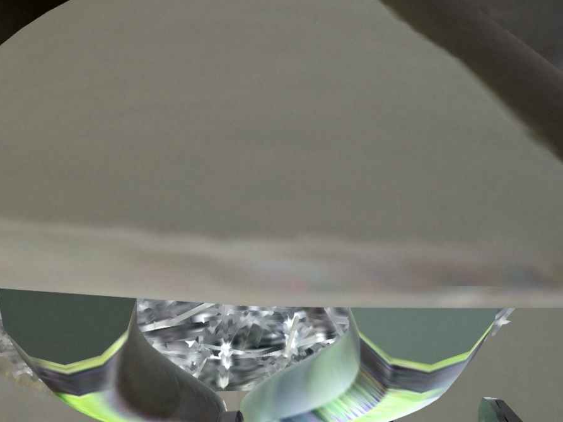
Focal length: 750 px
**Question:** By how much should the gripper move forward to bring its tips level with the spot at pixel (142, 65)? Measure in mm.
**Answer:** 11 millimeters

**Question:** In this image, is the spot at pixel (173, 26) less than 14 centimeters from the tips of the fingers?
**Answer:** yes

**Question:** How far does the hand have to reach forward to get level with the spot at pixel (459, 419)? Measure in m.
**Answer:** 0.085 meters

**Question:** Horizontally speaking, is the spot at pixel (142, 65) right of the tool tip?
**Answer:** no

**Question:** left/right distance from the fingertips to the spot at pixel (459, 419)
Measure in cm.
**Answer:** right: 7.5 centimeters

